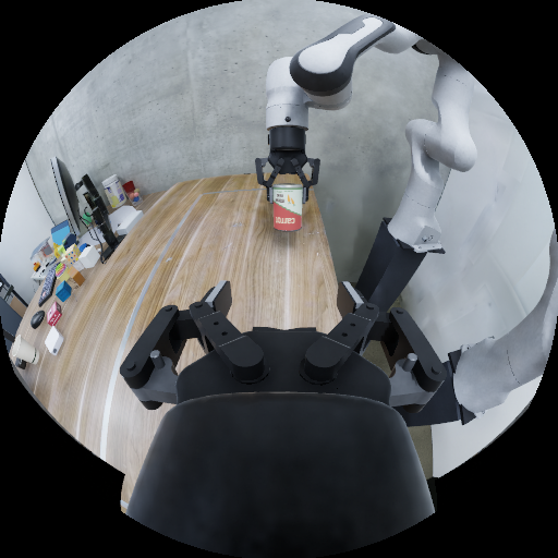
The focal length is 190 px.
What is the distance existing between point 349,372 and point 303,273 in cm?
38.1

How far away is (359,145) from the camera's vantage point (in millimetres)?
741

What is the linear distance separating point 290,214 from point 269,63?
78.9 cm

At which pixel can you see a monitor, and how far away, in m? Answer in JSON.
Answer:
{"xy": [74, 223], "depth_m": 0.470}

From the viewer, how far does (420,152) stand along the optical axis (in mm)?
349

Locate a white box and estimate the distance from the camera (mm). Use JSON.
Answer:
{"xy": [89, 253], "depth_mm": 507}

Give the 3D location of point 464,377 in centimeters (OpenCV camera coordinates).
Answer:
(36.7, 19.5, 21.9)

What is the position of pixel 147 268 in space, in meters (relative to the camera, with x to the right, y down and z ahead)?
(-0.370, -0.029, 0.459)

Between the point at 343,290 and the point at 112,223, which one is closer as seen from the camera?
the point at 343,290

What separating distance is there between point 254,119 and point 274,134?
0.591 meters

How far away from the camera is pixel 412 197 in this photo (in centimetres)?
42.8

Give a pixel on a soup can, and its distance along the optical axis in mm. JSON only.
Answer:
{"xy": [283, 205], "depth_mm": 385}

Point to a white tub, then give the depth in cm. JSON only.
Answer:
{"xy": [109, 184], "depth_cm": 75.9}

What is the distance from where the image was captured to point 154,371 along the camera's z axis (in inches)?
2.60

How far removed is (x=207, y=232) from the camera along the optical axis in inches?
21.72

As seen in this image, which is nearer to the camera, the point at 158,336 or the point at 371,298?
the point at 158,336

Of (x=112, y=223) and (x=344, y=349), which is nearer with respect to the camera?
(x=344, y=349)

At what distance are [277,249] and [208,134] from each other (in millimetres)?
751

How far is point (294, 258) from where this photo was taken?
47.0cm

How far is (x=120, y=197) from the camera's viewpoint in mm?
864

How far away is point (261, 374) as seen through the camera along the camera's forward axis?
0.062 metres
